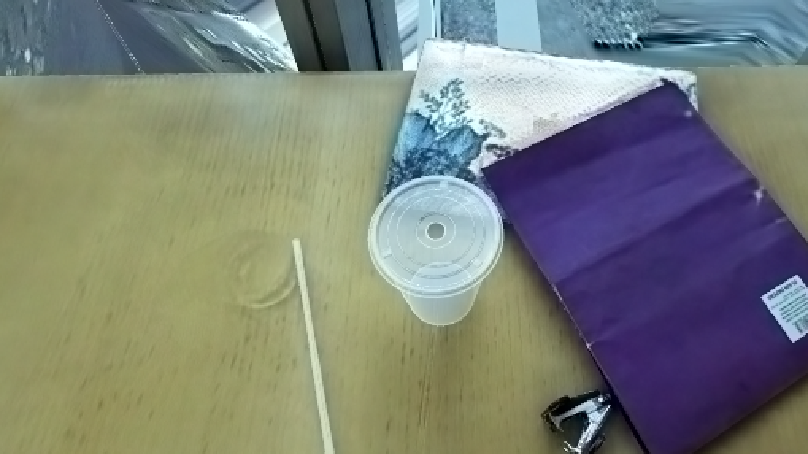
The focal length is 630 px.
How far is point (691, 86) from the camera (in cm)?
67.8
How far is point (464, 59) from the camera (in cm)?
68.9
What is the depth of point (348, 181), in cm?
62.1
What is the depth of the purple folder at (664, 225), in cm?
55.4
